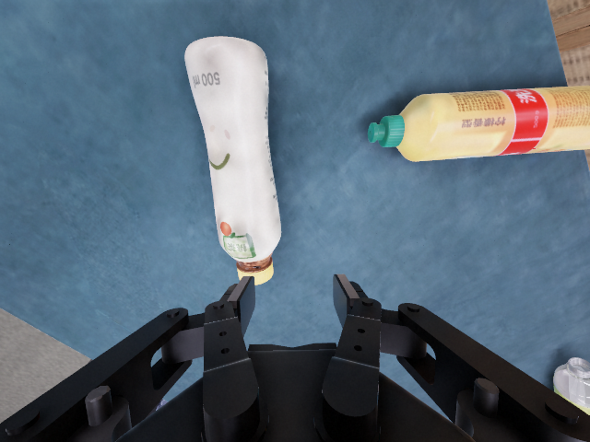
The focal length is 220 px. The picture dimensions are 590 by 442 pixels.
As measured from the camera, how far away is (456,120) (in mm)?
188

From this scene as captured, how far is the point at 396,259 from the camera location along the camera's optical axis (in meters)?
0.307

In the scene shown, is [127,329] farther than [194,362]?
No

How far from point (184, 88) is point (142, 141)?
0.072 metres

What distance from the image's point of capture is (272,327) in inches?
13.57

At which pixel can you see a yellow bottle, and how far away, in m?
(525, 125), 0.191 m

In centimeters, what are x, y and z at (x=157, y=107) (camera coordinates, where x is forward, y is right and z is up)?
(22.5, -13.8, 11.4)

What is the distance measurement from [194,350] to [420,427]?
8.6 centimetres

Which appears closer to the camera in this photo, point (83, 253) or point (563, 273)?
point (83, 253)

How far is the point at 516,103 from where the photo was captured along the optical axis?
0.189m

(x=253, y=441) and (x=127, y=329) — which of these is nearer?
(x=253, y=441)

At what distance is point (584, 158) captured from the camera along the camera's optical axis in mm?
264

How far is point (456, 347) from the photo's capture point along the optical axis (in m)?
0.074

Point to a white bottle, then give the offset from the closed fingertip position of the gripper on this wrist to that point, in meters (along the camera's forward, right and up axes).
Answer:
(242,199), offset (0.052, -0.045, 0.065)

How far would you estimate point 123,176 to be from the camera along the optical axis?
24.9 centimetres

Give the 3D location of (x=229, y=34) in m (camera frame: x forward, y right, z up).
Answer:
(0.205, -0.060, 0.170)

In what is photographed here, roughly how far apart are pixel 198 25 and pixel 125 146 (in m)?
0.139

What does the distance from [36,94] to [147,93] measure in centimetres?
10.5

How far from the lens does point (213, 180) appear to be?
0.668ft
